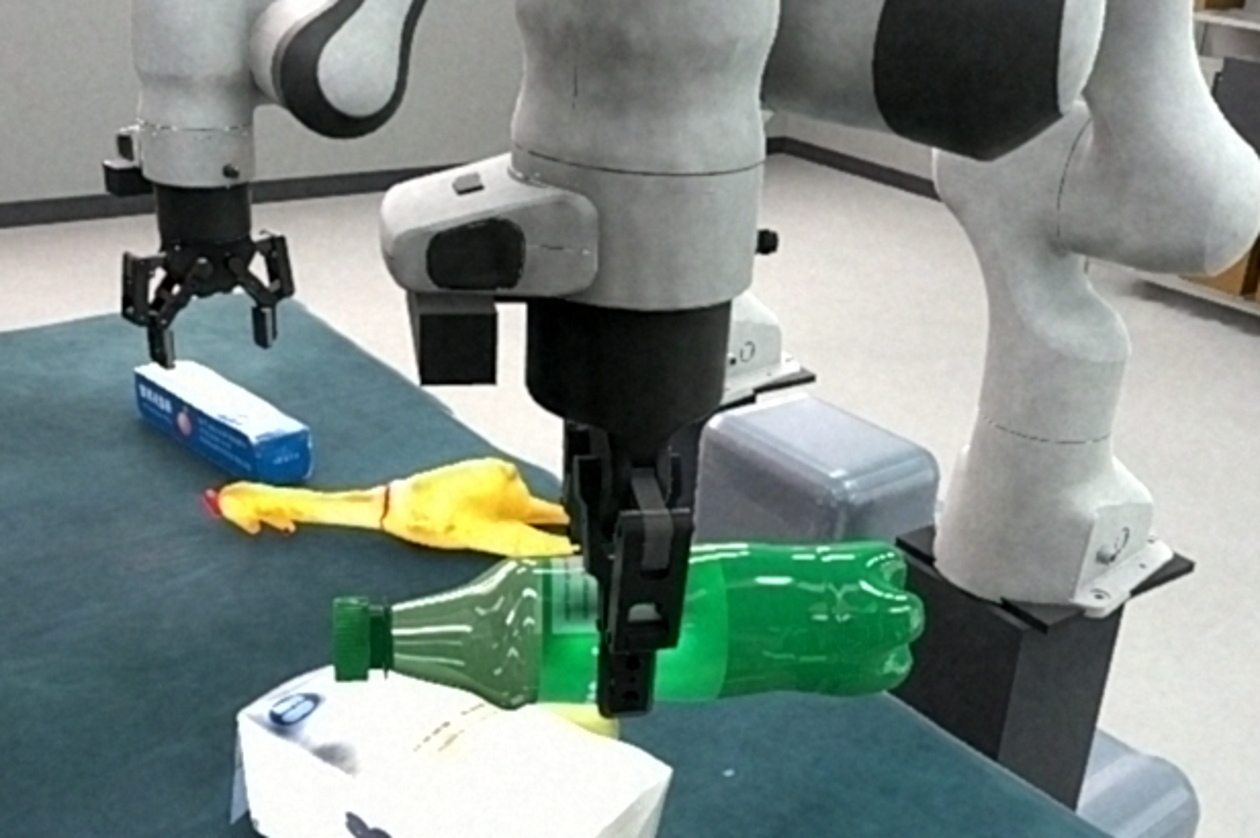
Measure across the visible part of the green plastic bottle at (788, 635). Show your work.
True span ~ 6.0 cm
Edge pixels: (787, 546), (789, 690)
Span in pixels = sqrt((789 - 787)**2 + (690 - 546)**2) = 144 px
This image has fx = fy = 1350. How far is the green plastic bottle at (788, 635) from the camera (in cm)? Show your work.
Distance = focal length * true span / span in pixels = 1350 * 6.0 / 144 = 56.2 cm
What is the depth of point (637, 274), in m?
0.446
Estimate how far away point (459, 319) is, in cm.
43.4
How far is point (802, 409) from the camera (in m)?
1.362
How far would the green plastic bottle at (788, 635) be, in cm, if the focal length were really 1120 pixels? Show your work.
Distance = focal length * true span / span in pixels = 1120 * 6.0 / 144 = 46.7 cm
